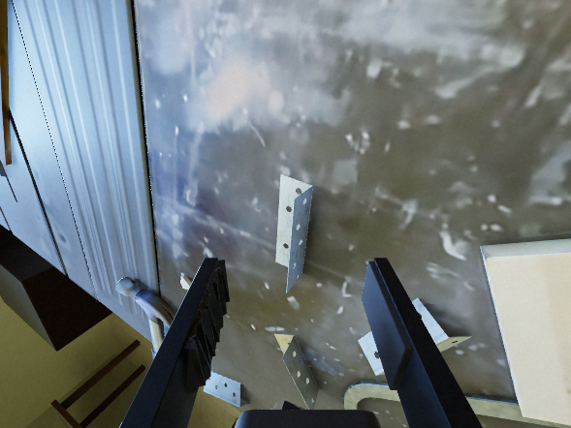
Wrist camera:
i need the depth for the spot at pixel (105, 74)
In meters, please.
0.270 m.
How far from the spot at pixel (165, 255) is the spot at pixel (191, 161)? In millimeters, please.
168 mm.
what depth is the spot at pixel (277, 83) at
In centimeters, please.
18.6 cm.
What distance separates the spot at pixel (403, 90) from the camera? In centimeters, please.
15.0 cm.
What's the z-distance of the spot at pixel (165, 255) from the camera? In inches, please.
14.2 in.
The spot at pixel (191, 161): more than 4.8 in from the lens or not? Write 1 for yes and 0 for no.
1
